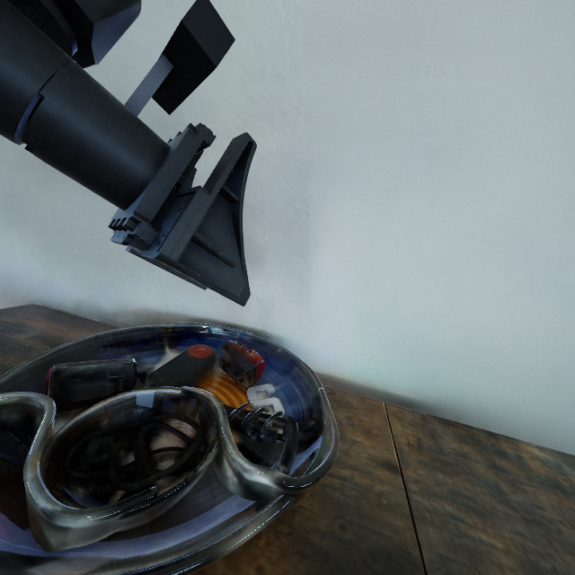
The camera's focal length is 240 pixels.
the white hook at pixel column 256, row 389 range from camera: 11 in
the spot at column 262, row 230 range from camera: 13 in
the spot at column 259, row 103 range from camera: 12 in
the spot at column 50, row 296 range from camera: 17 in
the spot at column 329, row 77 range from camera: 11 in
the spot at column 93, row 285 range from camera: 16 in
